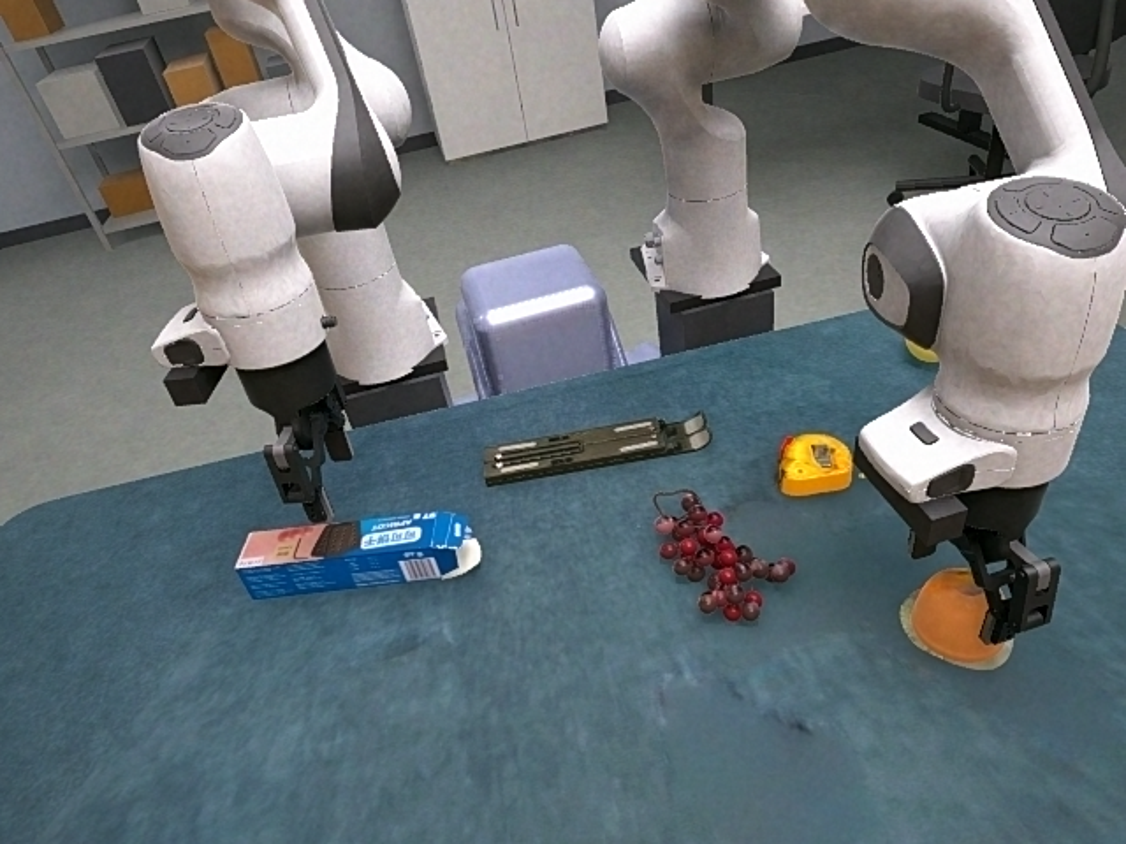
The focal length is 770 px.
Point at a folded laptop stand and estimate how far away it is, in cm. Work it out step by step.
Location: (609, 447)
Endpoints: (483, 467), (710, 428)
Apparent span = √((710 − 483)² + (467 − 428)²) = 230 px
Actual span ≈ 26.1 cm
Depth = focal length × actual span ÷ apparent span = 770 × 26.1 ÷ 230 = 87.4 cm
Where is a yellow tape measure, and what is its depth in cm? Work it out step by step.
Location: (813, 454)
Endpoints: (779, 465), (851, 465)
Apparent span = 851 − 779 = 72 px
Actual span ≈ 7.0 cm
Depth = focal length × actual span ÷ apparent span = 770 × 7.0 ÷ 72 = 74.9 cm
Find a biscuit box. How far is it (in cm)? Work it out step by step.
Location: (324, 547)
Endpoints: (234, 568), (476, 540)
Apparent span = √((476 − 234)² + (568 − 540)²) = 244 px
Actual span ≈ 24.0 cm
Depth = focal length × actual span ÷ apparent span = 770 × 24.0 ÷ 244 = 75.7 cm
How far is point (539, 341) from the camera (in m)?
1.17
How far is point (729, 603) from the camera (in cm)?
67.7
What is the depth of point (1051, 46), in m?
0.52
